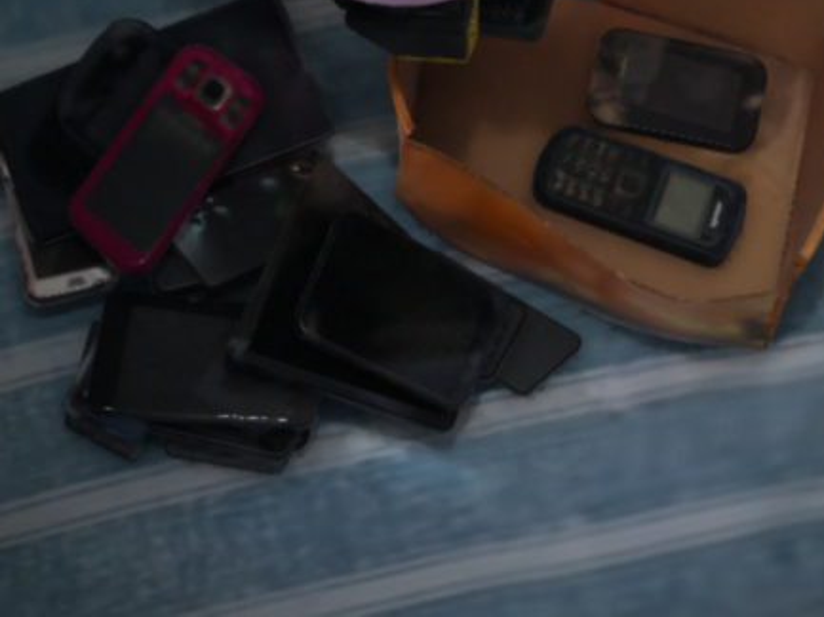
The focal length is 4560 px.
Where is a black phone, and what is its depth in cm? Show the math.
Pixel: (657, 75)
Opposite edges: (592, 73), (760, 108)
Size in the image = √((760 − 592)² + (108 − 73)²) = 172 px
True size ≈ 8.6 cm
Distance = focal length × true size ÷ size in the image = 4560 × 8.6 ÷ 172 = 228.0 cm
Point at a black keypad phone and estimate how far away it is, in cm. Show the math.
Pixel: (577, 174)
Opposite edges: (538, 157), (740, 231)
Size in the image = √((740 − 538)² + (231 − 157)²) = 215 px
True size ≈ 10.5 cm
Distance = focal length × true size ÷ size in the image = 4560 × 10.5 ÷ 215 = 222.7 cm
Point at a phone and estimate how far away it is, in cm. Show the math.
Pixel: (375, 324)
Opposite edges: (315, 266), (488, 353)
Size in the image = √((488 − 315)² + (353 − 266)²) = 194 px
True size ≈ 9.3 cm
Distance = focal length × true size ÷ size in the image = 4560 × 9.3 ÷ 194 = 218.6 cm
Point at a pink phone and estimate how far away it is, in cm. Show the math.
Pixel: (141, 181)
Opposite edges: (99, 252), (230, 63)
Size in the image = √((230 − 99)² + (252 − 63)²) = 230 px
True size ≈ 11.3 cm
Distance = focal length × true size ÷ size in the image = 4560 × 11.3 ÷ 230 = 224.0 cm
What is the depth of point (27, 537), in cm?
217.8
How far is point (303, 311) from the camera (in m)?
2.171
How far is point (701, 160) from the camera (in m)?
2.270
